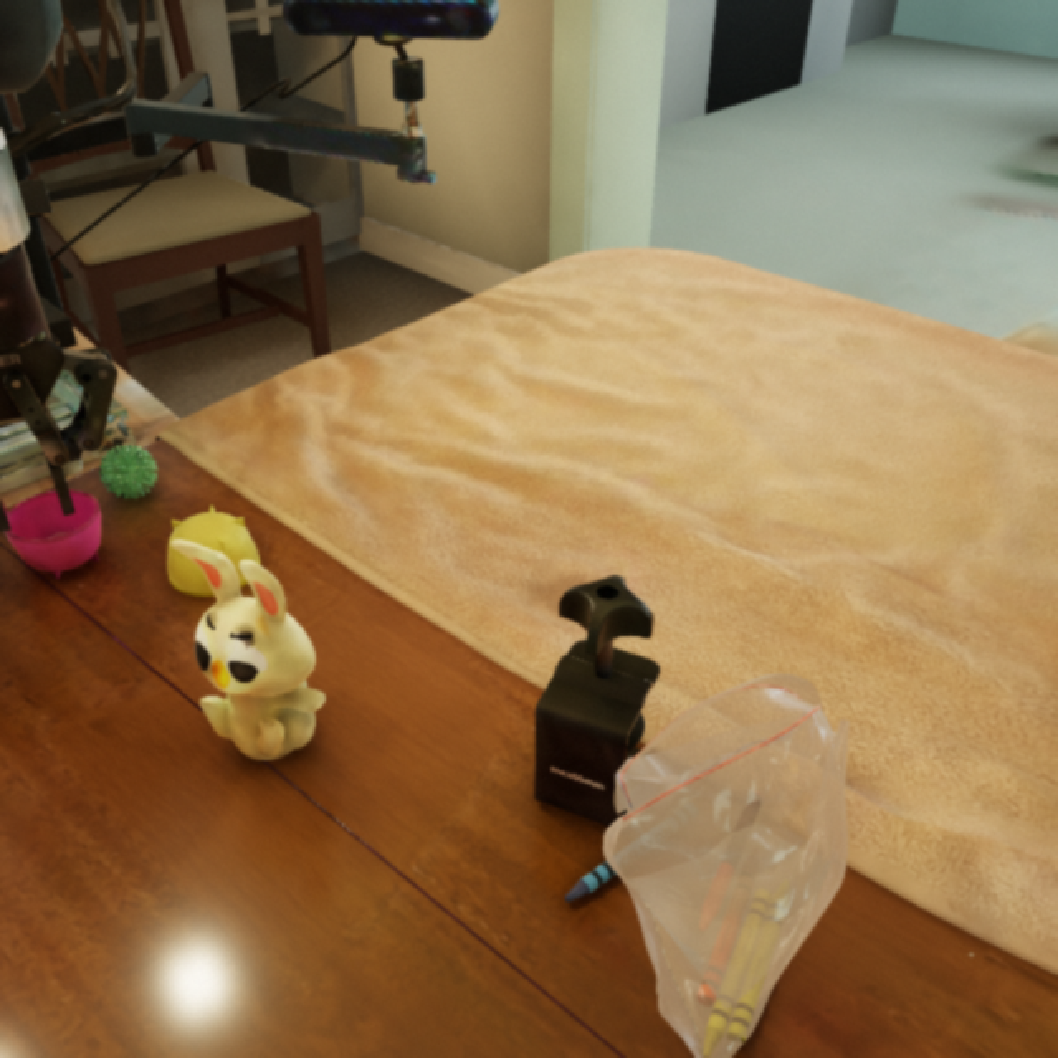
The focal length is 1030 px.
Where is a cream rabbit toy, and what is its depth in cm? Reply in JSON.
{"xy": [253, 662], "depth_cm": 49.3}
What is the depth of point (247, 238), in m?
2.18
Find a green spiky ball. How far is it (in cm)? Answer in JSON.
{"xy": [128, 465], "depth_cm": 73.3}
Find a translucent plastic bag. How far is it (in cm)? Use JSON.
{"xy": [714, 872], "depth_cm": 46.2}
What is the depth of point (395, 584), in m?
0.67
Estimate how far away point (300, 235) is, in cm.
225.7
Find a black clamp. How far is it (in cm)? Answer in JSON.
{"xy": [582, 781], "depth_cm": 50.3}
